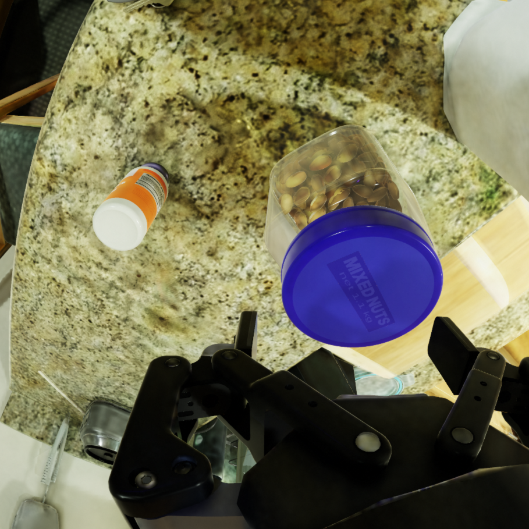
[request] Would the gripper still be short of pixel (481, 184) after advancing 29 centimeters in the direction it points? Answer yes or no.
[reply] No.
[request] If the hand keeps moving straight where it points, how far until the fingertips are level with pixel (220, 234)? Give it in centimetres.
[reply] That'd be 24.3 centimeters.
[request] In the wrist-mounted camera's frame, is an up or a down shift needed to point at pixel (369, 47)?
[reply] Up.
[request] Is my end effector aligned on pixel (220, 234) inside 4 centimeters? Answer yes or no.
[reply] No.
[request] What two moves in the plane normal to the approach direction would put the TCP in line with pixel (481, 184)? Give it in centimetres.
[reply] Translate 19.8 centimeters right and 7.6 centimeters up.
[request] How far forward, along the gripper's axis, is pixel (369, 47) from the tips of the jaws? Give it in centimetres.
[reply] I'd say 15.7 centimeters.
